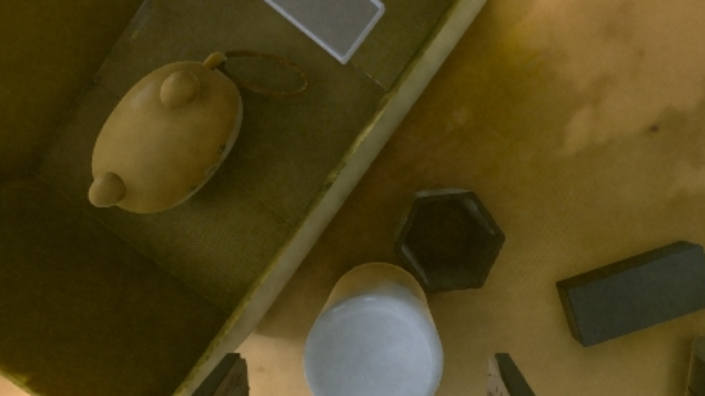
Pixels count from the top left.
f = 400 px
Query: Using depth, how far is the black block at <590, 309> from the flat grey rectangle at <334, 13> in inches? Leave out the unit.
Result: 7.0
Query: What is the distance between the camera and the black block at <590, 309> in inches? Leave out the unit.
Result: 7.0
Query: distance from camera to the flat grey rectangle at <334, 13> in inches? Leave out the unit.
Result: 7.2
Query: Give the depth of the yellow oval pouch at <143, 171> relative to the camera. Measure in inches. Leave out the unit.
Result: 6.0
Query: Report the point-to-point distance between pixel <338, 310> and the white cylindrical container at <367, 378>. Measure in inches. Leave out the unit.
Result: 1.1
